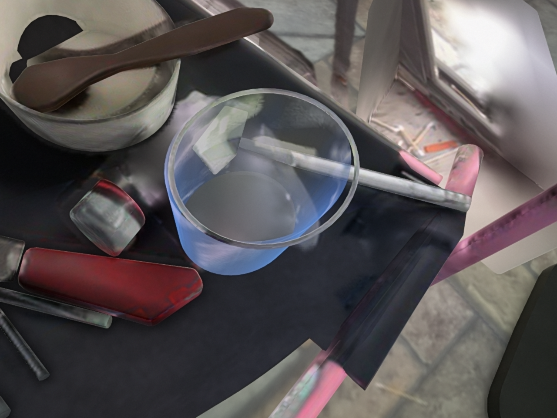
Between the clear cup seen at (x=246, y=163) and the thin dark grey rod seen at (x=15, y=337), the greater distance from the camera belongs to the clear cup.
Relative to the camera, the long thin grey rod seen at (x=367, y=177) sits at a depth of 28.1 centimeters.
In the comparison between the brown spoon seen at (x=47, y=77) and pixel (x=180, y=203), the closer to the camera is pixel (x=180, y=203).
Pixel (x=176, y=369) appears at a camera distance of 22.9 centimeters.
